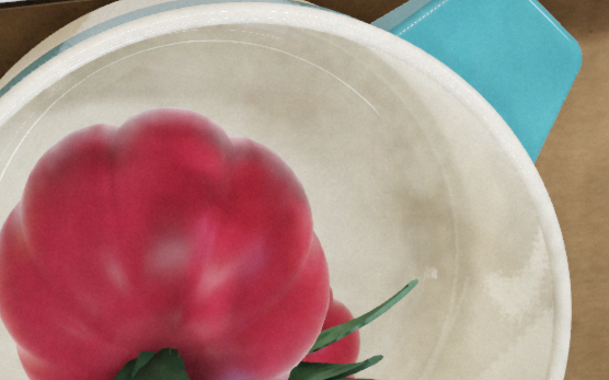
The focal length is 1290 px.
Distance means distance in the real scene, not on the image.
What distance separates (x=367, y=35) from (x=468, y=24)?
0.019 m

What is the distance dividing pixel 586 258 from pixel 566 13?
58 mm

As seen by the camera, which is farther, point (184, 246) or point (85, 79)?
point (85, 79)

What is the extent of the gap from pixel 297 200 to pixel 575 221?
0.534 feet

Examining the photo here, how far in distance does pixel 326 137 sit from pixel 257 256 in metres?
0.140

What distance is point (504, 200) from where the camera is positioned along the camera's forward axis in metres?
0.255

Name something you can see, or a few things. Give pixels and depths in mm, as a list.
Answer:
- red radish (135,244): 142 mm

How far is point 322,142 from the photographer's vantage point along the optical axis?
0.931 feet

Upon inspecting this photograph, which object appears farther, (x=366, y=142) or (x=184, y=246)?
(x=366, y=142)

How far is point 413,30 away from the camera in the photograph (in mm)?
225

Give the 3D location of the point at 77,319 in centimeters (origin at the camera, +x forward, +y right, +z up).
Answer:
(14.4, -2.5, -1.4)

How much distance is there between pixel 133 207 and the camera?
0.143m

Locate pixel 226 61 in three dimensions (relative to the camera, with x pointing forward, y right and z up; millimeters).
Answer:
(275, -17, 27)

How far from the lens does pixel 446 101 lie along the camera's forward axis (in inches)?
9.64

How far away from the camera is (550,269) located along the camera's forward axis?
24.1 centimetres

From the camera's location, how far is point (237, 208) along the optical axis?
147mm

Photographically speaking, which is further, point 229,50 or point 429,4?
point 229,50

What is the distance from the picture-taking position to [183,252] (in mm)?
142
